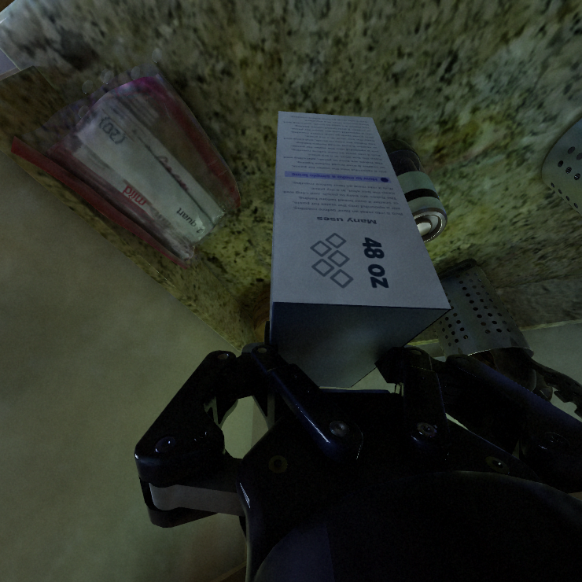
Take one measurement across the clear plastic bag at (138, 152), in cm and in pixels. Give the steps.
Physical size ~ 15.3 cm
Opposite edges: (99, 211), (178, 95)
Size in the image = sqrt((178 - 99)**2 + (211 - 95)**2) = 140 px
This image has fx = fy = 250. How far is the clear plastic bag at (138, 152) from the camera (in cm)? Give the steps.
Distance from the camera = focal length * physical size / size in the image = 250 * 15.3 / 140 = 27.3 cm
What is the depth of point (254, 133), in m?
0.305
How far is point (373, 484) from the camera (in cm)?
6.3
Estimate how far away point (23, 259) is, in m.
0.233
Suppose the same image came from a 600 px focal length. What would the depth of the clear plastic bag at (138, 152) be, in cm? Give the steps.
Distance from the camera = focal length * physical size / size in the image = 600 * 15.3 / 140 = 65.6 cm
